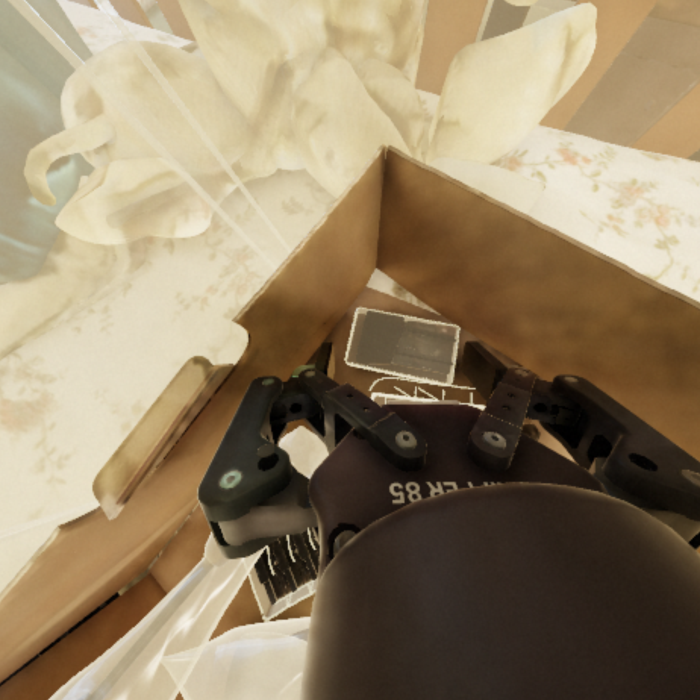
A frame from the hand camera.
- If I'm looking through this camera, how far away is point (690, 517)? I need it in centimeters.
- It's about 6.3cm away.
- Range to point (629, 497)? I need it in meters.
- Somewhere near 0.068m.
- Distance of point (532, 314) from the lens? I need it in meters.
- Looks like 0.120m.
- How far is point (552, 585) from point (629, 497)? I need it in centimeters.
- 7.0cm
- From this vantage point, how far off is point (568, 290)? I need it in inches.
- Estimated at 3.7in.
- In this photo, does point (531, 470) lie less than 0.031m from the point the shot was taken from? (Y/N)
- N.
